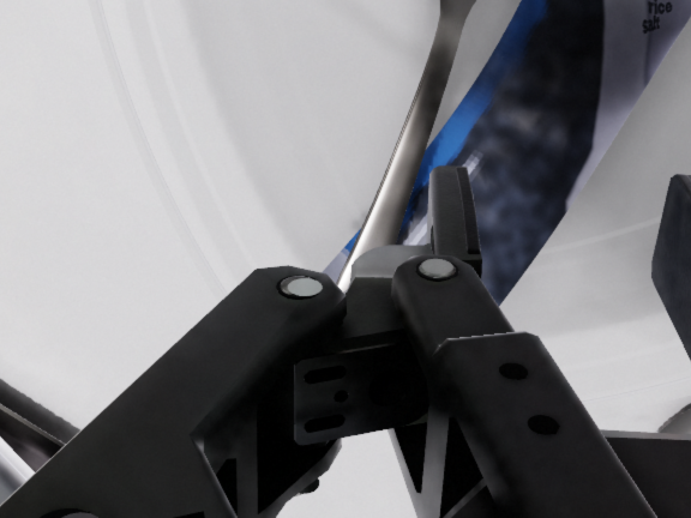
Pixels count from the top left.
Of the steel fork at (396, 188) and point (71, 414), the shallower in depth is the steel fork at (396, 188).
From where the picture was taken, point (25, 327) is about 0.300 m away.
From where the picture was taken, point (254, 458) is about 0.111 m away.
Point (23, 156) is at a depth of 0.269 m.
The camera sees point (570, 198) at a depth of 0.238 m.
